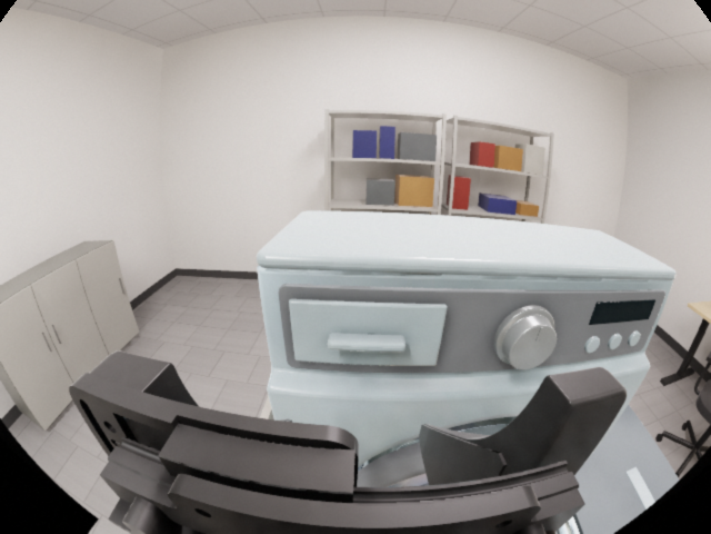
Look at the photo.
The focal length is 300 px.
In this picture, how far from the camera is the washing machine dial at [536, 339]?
170mm.

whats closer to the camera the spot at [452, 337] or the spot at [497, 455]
The spot at [497, 455].

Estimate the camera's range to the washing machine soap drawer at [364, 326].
187mm.

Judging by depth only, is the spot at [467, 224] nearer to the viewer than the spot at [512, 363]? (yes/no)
No.

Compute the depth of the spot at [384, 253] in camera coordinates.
183mm.

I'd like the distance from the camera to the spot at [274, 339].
204mm.

